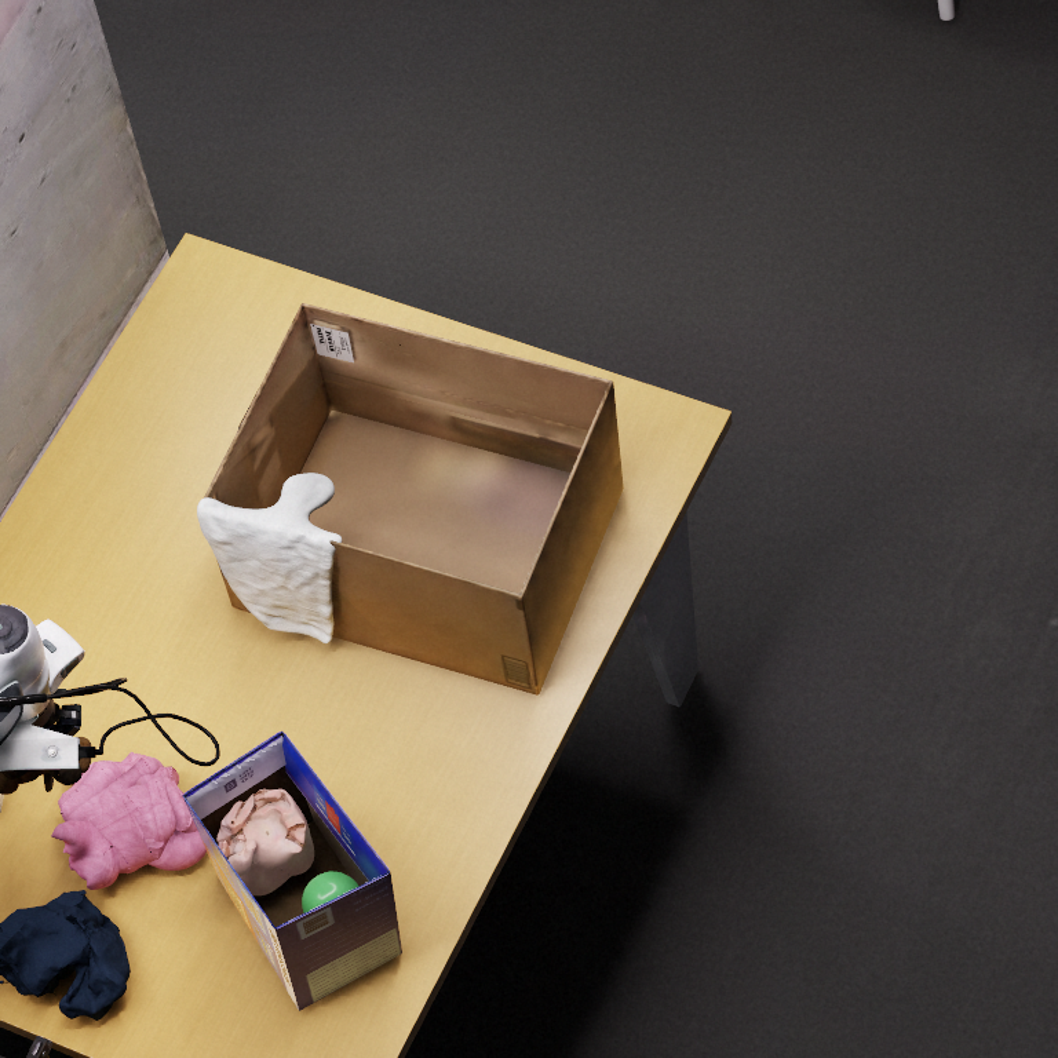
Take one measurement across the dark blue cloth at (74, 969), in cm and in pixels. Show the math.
True size ~ 18.5 cm
Endpoints: (21, 909), (110, 1009)
Size in pixels = sqrt((110 - 21)**2 + (1009 - 909)**2) = 134 px
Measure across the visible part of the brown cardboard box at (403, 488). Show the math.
True size ~ 53.0 cm
Endpoints: (232, 440), (600, 545)
Size in pixels = sqrt((600 - 232)**2 + (545 - 440)**2) = 383 px
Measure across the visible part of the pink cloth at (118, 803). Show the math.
True size ~ 15.2 cm
Endpoints: (107, 760), (135, 870)
Size in pixels = sqrt((135 - 107)**2 + (870 - 760)**2) = 114 px
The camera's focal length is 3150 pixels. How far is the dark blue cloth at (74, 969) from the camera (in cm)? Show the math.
Depth = focal length * true size / size in pixels = 3150 * 18.5 / 134 = 434.9 cm
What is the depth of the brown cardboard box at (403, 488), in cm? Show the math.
Depth = focal length * true size / size in pixels = 3150 * 53.0 / 383 = 435.9 cm
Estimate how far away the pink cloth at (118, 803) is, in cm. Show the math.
Depth = focal length * true size / size in pixels = 3150 * 15.2 / 114 = 420.0 cm
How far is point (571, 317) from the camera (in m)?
5.63
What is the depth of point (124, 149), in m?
4.59
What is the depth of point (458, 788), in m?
4.27
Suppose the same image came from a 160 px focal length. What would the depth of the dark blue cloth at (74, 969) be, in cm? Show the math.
Depth = focal length * true size / size in pixels = 160 * 18.5 / 134 = 22.1 cm
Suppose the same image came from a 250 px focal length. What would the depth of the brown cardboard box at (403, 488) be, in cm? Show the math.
Depth = focal length * true size / size in pixels = 250 * 53.0 / 383 = 34.6 cm
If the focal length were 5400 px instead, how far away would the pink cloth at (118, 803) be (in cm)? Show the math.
Depth = focal length * true size / size in pixels = 5400 * 15.2 / 114 = 720.0 cm
